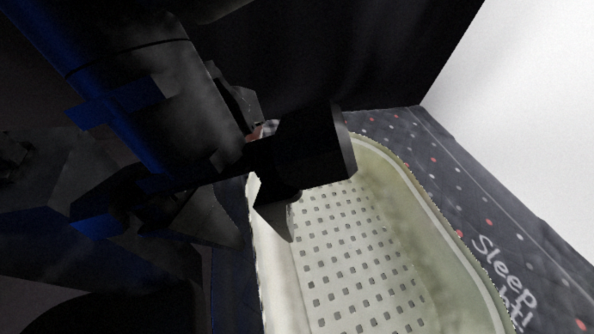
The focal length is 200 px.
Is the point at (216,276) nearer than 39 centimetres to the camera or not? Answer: yes
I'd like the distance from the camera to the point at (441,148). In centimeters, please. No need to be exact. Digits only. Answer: 39
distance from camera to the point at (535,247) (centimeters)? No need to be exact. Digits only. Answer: 27
